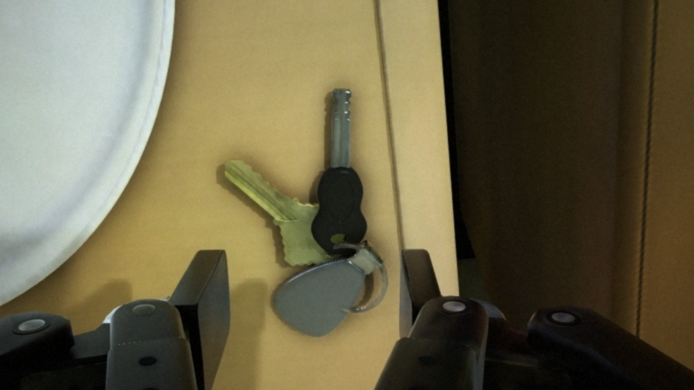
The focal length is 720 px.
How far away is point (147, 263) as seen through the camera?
10.31 inches

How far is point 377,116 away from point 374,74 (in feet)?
0.046

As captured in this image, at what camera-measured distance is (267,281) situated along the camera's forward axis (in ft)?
0.867

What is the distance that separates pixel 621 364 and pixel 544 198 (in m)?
0.346

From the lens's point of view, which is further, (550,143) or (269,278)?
(550,143)

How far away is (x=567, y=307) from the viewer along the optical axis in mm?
128

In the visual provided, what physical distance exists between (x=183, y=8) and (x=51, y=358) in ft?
0.456

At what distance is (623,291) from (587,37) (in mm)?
115

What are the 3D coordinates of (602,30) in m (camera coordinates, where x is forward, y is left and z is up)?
(0.302, -0.108, 0.069)

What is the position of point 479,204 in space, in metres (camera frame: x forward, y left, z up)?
(0.762, -0.141, -0.010)

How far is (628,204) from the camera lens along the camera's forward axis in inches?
11.89

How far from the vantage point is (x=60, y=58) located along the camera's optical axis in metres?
0.228

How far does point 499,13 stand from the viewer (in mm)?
527

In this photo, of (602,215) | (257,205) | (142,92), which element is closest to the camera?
(142,92)

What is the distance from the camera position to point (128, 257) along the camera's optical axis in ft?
0.856

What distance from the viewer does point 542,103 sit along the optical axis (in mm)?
421

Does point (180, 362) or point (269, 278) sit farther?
point (269, 278)
